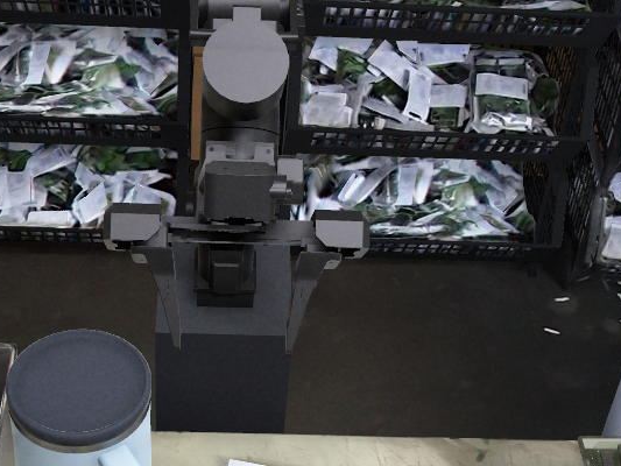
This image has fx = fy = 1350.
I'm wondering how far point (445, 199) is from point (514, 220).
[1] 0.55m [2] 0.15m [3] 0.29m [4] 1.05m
2
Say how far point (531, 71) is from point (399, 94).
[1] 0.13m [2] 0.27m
2
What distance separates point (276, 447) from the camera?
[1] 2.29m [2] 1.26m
2
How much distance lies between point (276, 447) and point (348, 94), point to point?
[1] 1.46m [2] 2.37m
1
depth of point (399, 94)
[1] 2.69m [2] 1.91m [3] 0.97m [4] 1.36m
1
